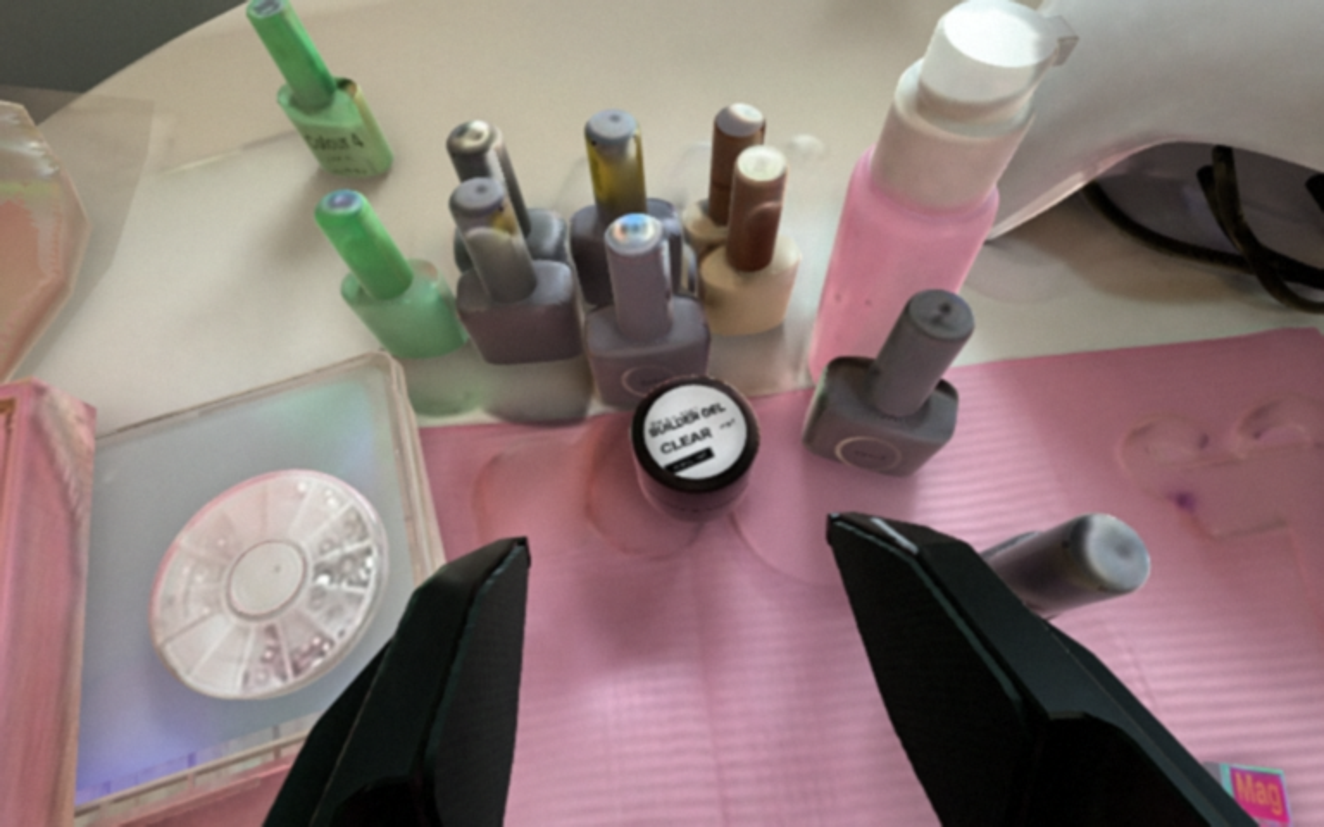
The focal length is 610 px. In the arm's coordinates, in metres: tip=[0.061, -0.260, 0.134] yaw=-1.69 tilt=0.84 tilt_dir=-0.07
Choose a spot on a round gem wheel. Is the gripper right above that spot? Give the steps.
Round gem wheel: at (245, 626)
Spot straight below the gripper: (682, 610)
Error right in the picture ≈ -0.109 m
Error up in the picture ≈ 0.000 m
Picture right, in the arm's axes = (cos(yaw), sin(yaw)) = (cos(-1.69), sin(-1.69)) = (-0.119, -0.993)
Picture up, in the arm's axes = (-sin(yaw), cos(yaw)) = (0.993, -0.119)
Move = error right · picture right + error up · picture up = -0.109 · (-0.119, -0.993) + 0.000 · (0.993, -0.119) = (0.013, 0.108) m
Goal = tip + move = (0.061, -0.260) + (0.013, 0.108) = (0.074, -0.152) m
Length of the move = √(0.013² + 0.108²) = 0.109 m
Lined up (within 0.02 m)? 0.109 ≥ 0.02, so no
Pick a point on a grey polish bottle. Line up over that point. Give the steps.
Grey polish bottle: at (487, 319)
Spot straight below the gripper: (682, 610)
Error right in the picture ≈ -0.055 m
Error up in the picture ≈ 0.087 m
Picture right, in the arm's axes = (cos(yaw), sin(yaw)) = (cos(-1.69), sin(-1.69)) = (-0.119, -0.993)
Picture up, in the arm's axes = (-sin(yaw), cos(yaw)) = (0.993, -0.119)
Move = error right · picture right + error up · picture up = -0.055 · (-0.119, -0.993) + 0.087 · (0.993, -0.119) = (0.093, 0.044) m
Goal = tip + move = (0.061, -0.260) + (0.093, 0.044) = (0.154, -0.216) m
Length of the move = √(0.093² + 0.044²) = 0.103 m
Lined up already (within 0.02 m)? 0.103 ≥ 0.02, so no
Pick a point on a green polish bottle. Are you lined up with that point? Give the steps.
Green polish bottle: at (397, 319)
Spot straight below the gripper: (682, 610)
Error right in the picture ≈ -0.085 m
Error up in the picture ≈ 0.093 m
Picture right, in the arm's axes = (cos(yaw), sin(yaw)) = (cos(-1.69), sin(-1.69)) = (-0.119, -0.993)
Picture up, in the arm's axes = (-sin(yaw), cos(yaw)) = (0.993, -0.119)
Move = error right · picture right + error up · picture up = -0.085 · (-0.119, -0.993) + 0.093 · (0.993, -0.119) = (0.102, 0.073) m
Goal = tip + move = (0.061, -0.260) + (0.102, 0.073) = (0.163, -0.187) m
Length of the move = √(0.102² + 0.073²) = 0.125 m
Lined up (within 0.02 m)? 0.125 ≥ 0.02, so no
